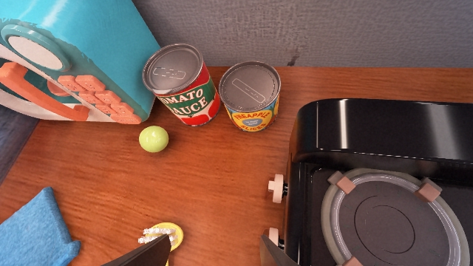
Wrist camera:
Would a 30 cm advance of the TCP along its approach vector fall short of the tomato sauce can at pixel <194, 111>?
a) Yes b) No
b) No
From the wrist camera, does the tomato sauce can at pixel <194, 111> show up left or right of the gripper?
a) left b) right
a) left
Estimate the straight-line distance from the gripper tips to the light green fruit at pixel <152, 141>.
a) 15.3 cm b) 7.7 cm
a) 15.3 cm
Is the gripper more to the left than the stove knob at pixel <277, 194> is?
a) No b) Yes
b) Yes
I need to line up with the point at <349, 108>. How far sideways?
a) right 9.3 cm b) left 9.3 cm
a) right 9.3 cm
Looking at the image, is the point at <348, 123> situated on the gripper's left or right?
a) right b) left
a) right
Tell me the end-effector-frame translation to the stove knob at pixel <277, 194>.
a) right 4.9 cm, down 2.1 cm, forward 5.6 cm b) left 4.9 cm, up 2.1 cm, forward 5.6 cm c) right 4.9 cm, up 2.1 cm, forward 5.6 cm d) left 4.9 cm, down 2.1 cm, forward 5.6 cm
a) right 4.9 cm, down 2.1 cm, forward 5.6 cm
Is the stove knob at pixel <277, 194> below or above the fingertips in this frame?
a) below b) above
b) above
